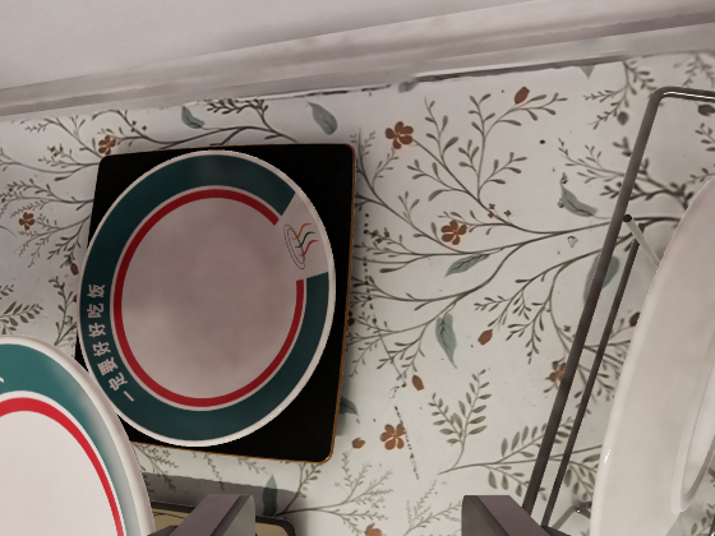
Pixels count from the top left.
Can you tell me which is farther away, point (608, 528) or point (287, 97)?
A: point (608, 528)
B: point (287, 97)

B

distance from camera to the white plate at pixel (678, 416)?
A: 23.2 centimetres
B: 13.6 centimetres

A

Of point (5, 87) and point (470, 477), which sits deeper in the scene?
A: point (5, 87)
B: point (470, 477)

A

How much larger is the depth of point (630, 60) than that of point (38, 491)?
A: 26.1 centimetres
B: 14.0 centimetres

B

